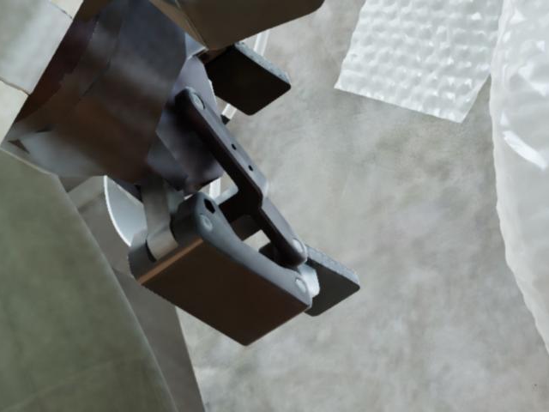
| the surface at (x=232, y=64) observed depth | 637 millimeters. |
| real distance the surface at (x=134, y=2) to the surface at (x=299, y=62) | 371 millimeters. |
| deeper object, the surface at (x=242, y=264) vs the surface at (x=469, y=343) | The surface at (x=469, y=343). |
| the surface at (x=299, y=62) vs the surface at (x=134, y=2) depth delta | 367 millimeters. |
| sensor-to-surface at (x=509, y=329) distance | 761 millimeters. |
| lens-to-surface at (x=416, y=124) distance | 827 millimeters. |
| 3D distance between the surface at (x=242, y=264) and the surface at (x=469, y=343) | 261 millimeters. |
